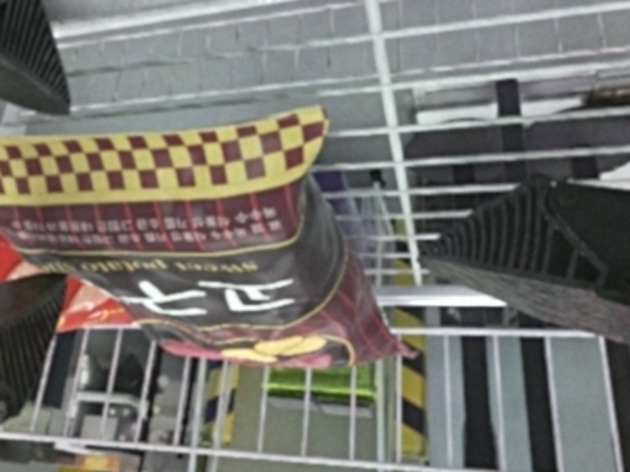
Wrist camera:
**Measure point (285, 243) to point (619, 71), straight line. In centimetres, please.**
Somewhere around 147.4 centimetres.

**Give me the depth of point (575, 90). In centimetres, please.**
147.9 centimetres or so.

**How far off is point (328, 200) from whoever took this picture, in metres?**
Maybe 1.618 metres.

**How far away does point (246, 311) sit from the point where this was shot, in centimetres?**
Somewhere near 21.7 centimetres.

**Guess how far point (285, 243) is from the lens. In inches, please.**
Somewhere near 6.7 inches.

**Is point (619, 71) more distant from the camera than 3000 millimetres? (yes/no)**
no

